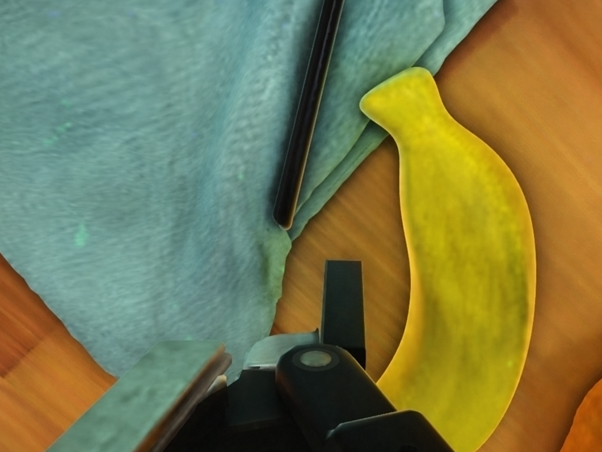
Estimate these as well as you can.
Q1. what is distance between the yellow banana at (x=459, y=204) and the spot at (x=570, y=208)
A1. My estimate is 0.043m.

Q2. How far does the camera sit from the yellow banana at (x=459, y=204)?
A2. Approximately 0.166m.

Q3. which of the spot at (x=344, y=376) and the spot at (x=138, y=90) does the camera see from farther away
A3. It would be the spot at (x=138, y=90).

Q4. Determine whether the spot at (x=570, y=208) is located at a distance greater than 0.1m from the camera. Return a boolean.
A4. true

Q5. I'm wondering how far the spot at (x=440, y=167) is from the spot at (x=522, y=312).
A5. Estimated: 0.034m.

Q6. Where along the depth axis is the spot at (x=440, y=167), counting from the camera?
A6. The depth is 0.166m.

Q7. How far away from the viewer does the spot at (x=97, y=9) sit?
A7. Around 0.175m.

